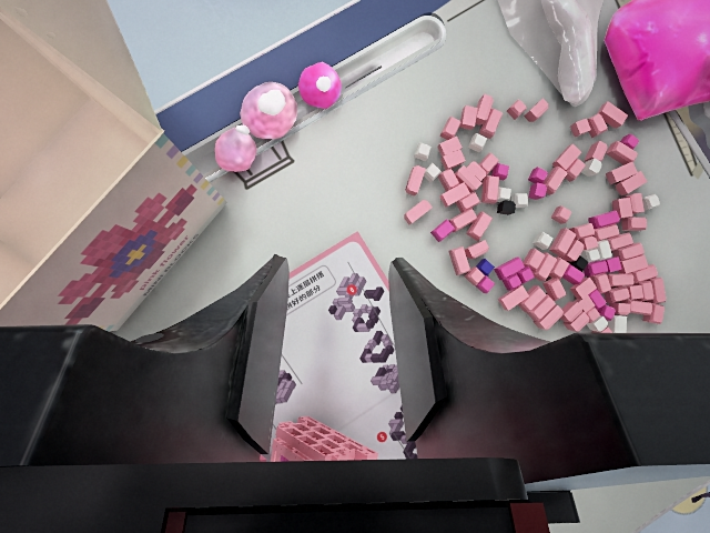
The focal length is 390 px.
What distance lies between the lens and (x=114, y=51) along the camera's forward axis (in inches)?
5.24

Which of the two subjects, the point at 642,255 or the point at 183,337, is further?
the point at 642,255

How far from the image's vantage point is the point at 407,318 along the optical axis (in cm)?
11.5

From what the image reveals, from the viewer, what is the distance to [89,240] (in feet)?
0.486

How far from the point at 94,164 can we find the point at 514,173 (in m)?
0.261

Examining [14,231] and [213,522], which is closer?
[213,522]

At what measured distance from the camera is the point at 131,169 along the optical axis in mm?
141

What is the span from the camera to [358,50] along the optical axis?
0.252m

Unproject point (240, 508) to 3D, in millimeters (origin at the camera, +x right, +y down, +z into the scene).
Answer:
(-9, 19, 31)

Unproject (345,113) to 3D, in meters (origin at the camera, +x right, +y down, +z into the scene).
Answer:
(-0.006, -0.098, 0.249)

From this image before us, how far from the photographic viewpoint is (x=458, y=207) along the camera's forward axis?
251mm

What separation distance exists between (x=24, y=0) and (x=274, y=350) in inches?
5.89

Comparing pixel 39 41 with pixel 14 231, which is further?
pixel 14 231

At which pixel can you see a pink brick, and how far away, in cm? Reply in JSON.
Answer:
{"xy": [486, 128], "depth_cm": 24.8}

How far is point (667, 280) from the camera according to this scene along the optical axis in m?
0.262

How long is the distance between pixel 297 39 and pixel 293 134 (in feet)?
0.205

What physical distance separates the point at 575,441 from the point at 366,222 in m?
0.212

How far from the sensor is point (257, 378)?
0.101m
